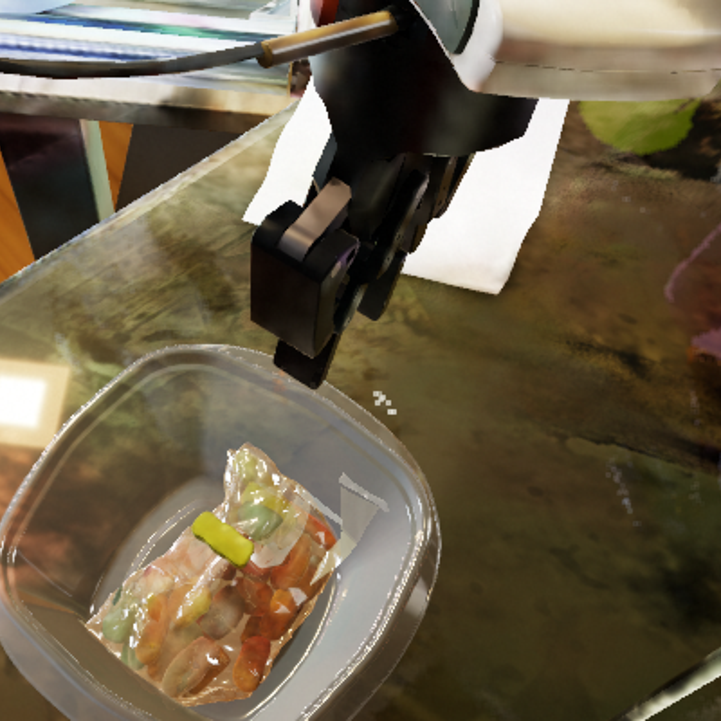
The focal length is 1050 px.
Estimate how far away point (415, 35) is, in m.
0.29
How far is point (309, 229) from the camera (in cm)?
32.4
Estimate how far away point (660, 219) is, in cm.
61.1
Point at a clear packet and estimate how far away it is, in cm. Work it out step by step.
Pixel: (213, 642)
Opposite edges: (174, 542), (290, 638)
Span in the image = √((290 - 174)² + (638 - 542)²) = 151 px
True span ≈ 6.9 cm
Distance from the camera = focal length · true span / span in the image = 1050 · 6.9 / 151 = 48.0 cm
